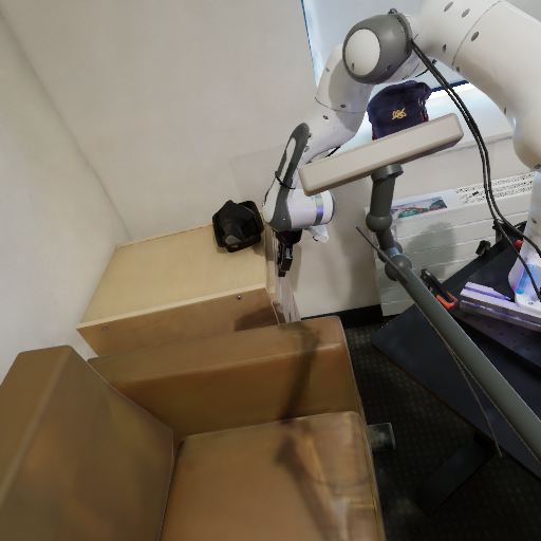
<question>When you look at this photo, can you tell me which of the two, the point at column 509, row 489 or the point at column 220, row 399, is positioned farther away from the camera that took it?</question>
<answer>Of the pair the point at column 509, row 489 and the point at column 220, row 399, the one farther out is the point at column 509, row 489.</answer>
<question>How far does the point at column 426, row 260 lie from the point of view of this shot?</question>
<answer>The point at column 426, row 260 lies at roughly 149 centimetres from the camera.</answer>
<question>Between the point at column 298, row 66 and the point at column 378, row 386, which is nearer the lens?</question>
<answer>Checking the point at column 378, row 386 against the point at column 298, row 66, the one with less depth is the point at column 298, row 66.</answer>
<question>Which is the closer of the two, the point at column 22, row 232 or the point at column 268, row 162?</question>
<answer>Comparing the point at column 22, row 232 with the point at column 268, row 162, the nearer to the camera is the point at column 22, row 232.</answer>
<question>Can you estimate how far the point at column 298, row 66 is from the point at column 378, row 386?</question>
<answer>The real-world distance between the point at column 378, row 386 and the point at column 298, row 66 is approximately 118 centimetres.</answer>
